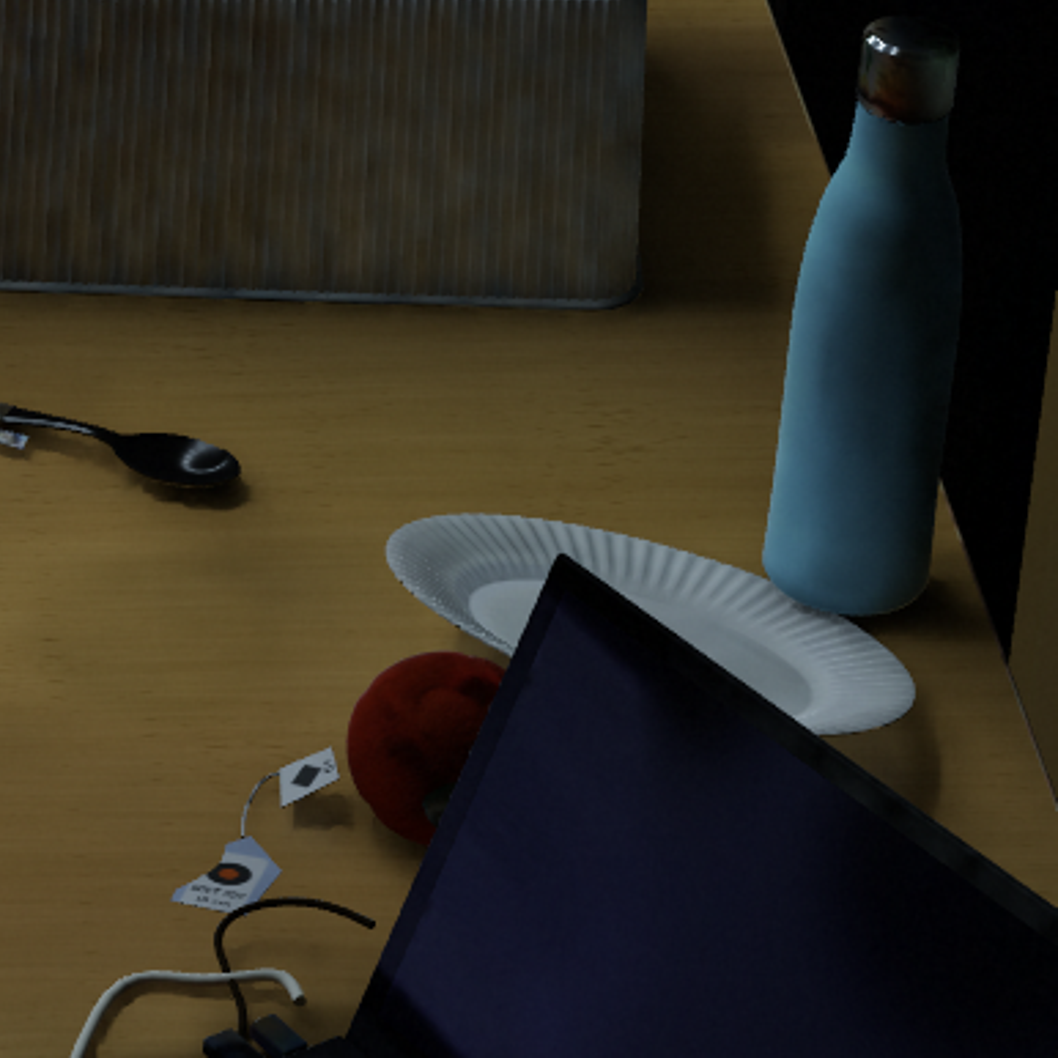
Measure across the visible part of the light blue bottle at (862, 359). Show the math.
Physical size ≈ 6.9 cm
Edges: (789, 350), (953, 371)
Size in the image = √((953 − 789)² + (371 − 350)²) = 165 px
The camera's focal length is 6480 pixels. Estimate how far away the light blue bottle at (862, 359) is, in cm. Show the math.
Depth = focal length × physical size / size in the image = 6480 × 6.9 / 165 = 271.0 cm
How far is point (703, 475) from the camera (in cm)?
285.6
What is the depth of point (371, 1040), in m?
2.465
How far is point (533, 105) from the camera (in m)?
2.928
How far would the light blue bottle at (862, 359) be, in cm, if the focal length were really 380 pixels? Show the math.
Depth = focal length × physical size / size in the image = 380 × 6.9 / 165 = 15.9 cm
